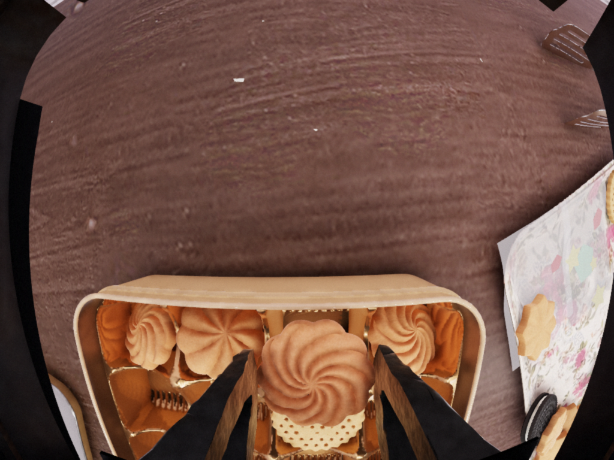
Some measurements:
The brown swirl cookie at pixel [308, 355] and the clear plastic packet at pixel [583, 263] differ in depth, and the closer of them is the brown swirl cookie.
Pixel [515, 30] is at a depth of 14.8 centimeters.
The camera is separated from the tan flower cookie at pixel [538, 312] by 13.3 centimeters.
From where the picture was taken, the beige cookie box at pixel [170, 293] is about 10.9 centimeters away.
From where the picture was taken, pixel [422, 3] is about 14.9 centimeters away.
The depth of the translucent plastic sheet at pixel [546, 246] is 13.6 centimeters.
